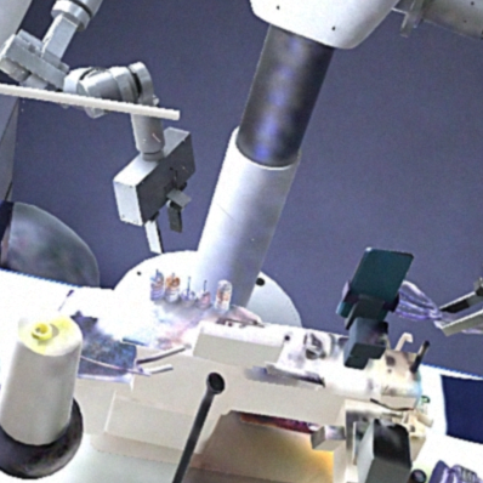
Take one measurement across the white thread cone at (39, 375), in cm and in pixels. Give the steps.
Real size: about 8.8 cm
Opposite edges: (3, 370), (76, 382)
Size in the image = sqrt((76 - 3)^2 + (382 - 370)^2) = 74 px
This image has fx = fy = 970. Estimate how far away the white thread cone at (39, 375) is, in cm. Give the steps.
Depth = focal length * real size / size in the image = 970 * 8.8 / 74 = 115.4 cm
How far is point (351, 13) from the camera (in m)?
1.78
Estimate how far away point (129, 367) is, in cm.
143.5
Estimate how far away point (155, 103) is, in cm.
152.1
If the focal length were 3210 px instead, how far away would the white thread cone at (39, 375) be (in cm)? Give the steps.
Depth = focal length * real size / size in the image = 3210 * 8.8 / 74 = 381.7 cm
